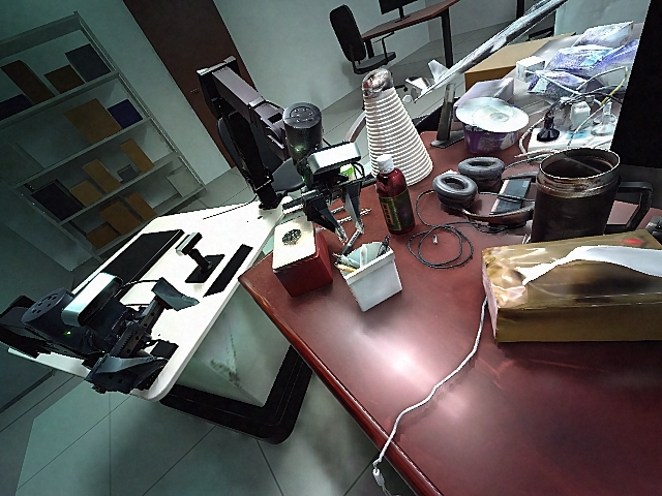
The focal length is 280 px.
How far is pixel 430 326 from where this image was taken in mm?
424

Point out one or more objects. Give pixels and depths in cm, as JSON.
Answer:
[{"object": "purple tub", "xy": [491, 115], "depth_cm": 64.4}, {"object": "long grey rod", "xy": [493, 47], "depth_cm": 57.1}, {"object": "black thermos", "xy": [571, 186], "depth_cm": 33.7}]

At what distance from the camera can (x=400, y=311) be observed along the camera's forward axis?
0.46m

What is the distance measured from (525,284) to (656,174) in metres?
0.21

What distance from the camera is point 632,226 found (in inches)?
14.15

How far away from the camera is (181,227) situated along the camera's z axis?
3.694 ft

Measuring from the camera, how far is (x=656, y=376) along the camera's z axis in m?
0.29

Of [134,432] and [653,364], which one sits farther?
[134,432]

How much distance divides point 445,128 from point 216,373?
97.5 cm

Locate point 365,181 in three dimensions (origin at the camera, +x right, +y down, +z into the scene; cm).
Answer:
(5.9, -11.4, 47.8)

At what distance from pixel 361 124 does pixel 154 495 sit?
61.03 inches

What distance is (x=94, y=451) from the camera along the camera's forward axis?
1.33 meters

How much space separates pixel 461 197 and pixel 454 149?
0.30m

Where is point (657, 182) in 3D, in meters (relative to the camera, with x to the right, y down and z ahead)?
(0.393, -0.079, 0.337)

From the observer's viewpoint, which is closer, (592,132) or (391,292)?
(391,292)

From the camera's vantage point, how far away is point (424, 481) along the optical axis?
299 mm

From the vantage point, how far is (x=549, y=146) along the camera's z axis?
58.3cm

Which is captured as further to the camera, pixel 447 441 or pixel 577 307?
pixel 447 441
